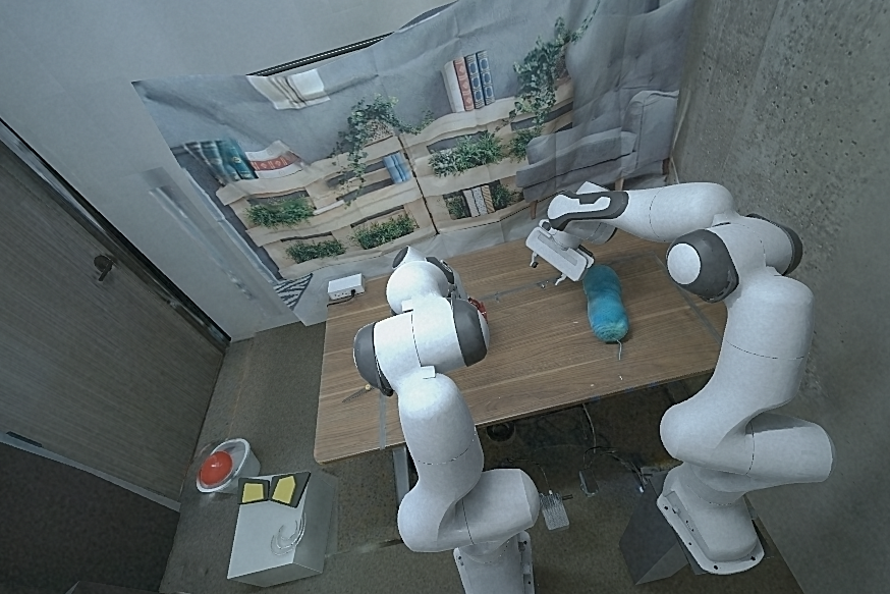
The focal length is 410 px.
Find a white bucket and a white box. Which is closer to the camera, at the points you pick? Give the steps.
White bucket: pixel (233, 452), depth ≈ 216.1 cm
White box: pixel (282, 510), depth ≈ 174.0 cm
Depths: 174.0 < 216.1
Closer to the camera: white box
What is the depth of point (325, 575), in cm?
179.1
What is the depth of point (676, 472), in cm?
93.3
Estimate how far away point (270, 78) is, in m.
1.08
